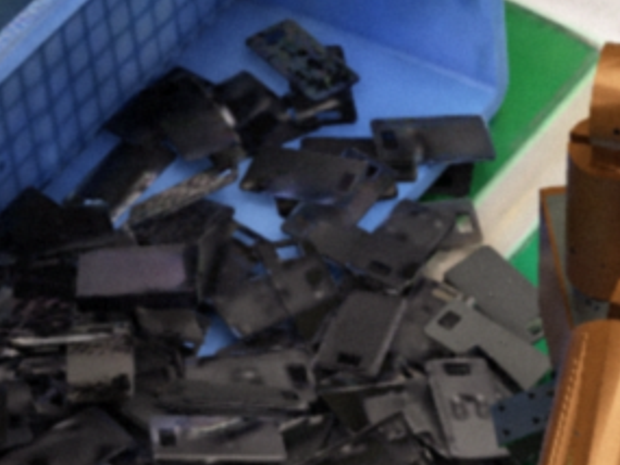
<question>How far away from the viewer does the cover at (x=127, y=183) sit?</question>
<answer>I'd estimate 6.9 feet.</answer>
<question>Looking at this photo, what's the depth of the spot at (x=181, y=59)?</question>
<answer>I'd say 7.1 feet.</answer>
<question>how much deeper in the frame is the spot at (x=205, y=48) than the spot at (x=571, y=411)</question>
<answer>Estimated 2.0 feet.</answer>
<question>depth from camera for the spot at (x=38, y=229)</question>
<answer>It's roughly 6.7 feet from the lens.</answer>
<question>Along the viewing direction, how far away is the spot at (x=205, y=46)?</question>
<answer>I'd estimate 7.1 feet.</answer>
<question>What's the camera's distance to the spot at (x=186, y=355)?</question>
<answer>Roughly 6.5 feet.</answer>
